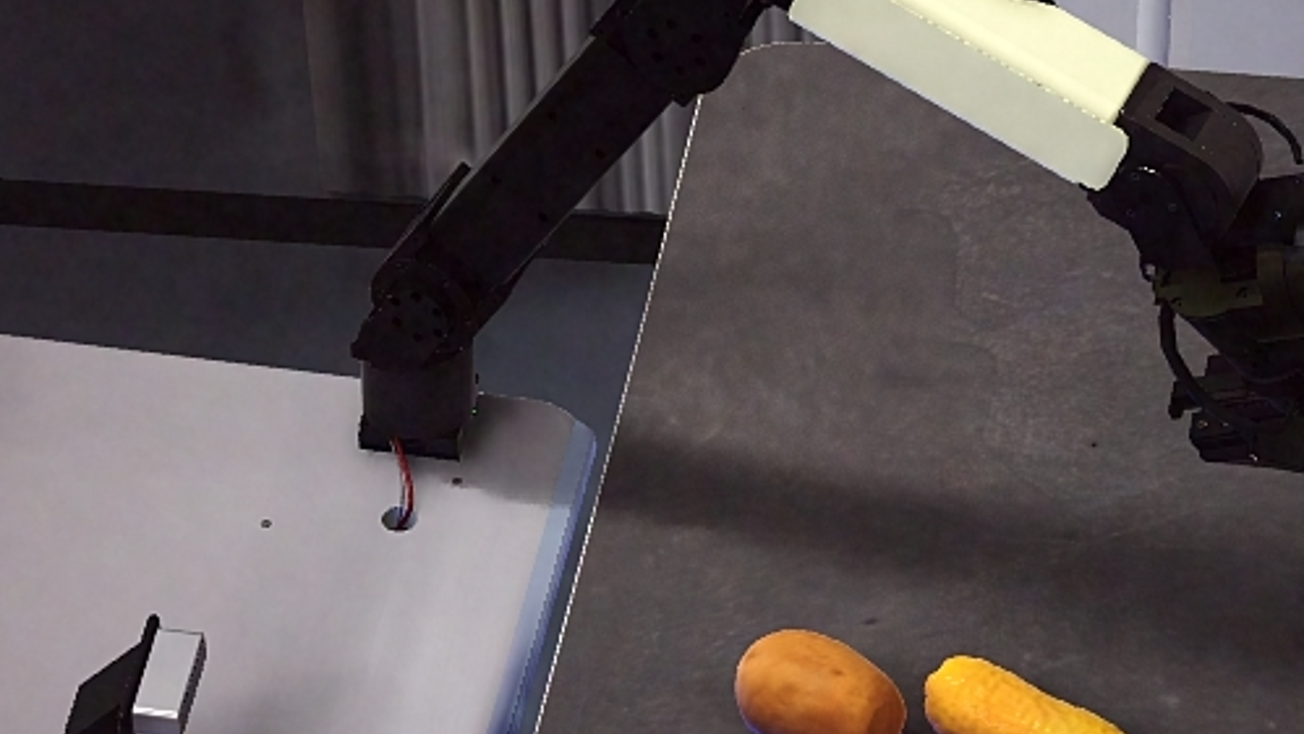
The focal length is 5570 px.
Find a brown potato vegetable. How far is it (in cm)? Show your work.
Pixel: (780, 690)
Opposite edges: (736, 667), (903, 727)
Apparent span = sqrt((903 - 736)**2 + (727 - 667)**2) = 177 px
Actual span ~ 9.1 cm
Distance from the camera = focal length * actual span / apparent span = 5570 * 9.1 / 177 = 286.4 cm
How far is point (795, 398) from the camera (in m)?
3.003
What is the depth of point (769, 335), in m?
3.042
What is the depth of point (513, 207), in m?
2.818
